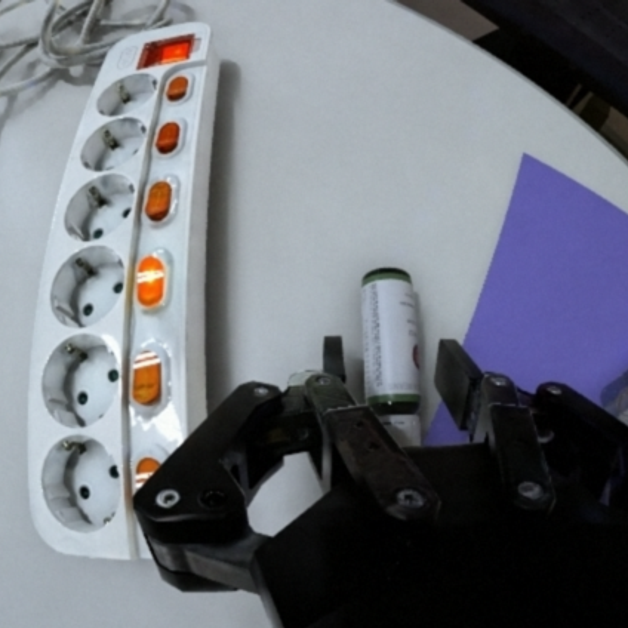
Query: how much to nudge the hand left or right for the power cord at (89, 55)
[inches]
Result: 7.8 in left
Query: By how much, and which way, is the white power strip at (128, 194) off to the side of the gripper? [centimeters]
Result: 12.9 cm left
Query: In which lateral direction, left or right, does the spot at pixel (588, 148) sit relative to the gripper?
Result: right
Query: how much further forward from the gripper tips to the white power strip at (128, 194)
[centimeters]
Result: 5.4 cm
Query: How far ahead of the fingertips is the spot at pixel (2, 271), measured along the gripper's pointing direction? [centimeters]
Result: 5.3 cm
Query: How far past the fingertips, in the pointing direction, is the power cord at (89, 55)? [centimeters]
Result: 13.6 cm
